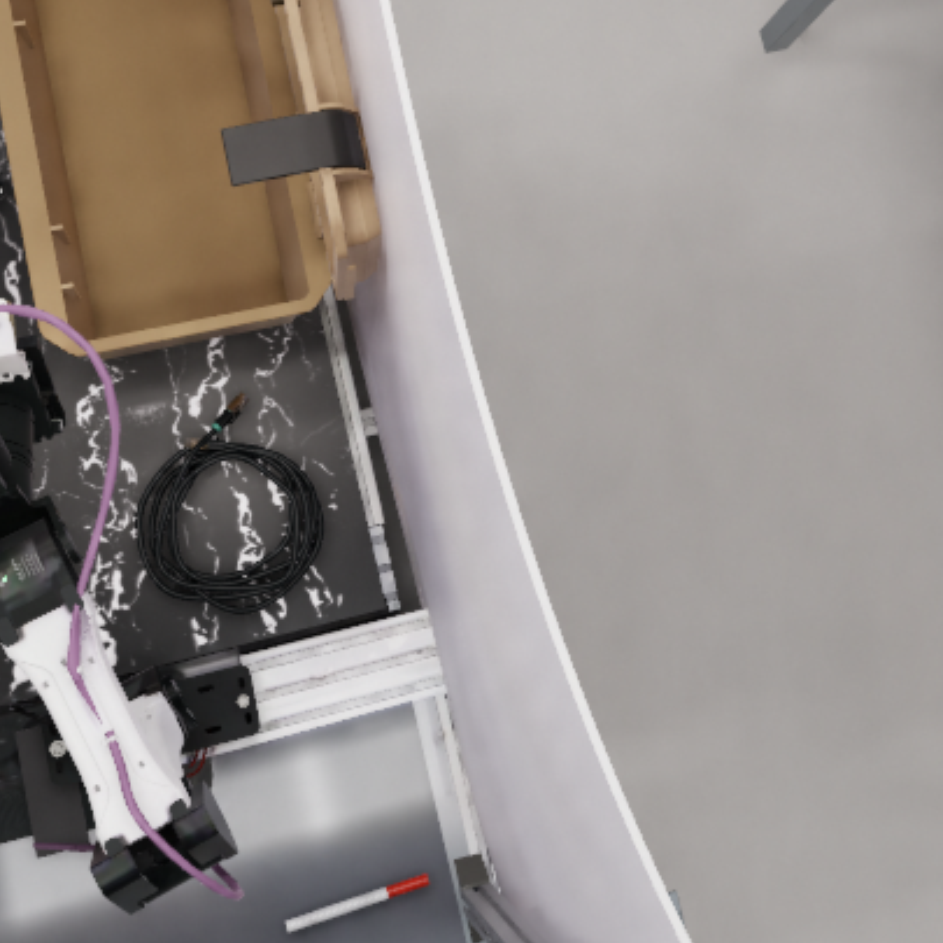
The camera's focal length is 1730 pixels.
I'm about to grab the coiled black cable. How wide is it?
0.18 metres.

distance from the coiled black cable at (199,452) to the tan hard case at (131,119)?
0.36 metres.

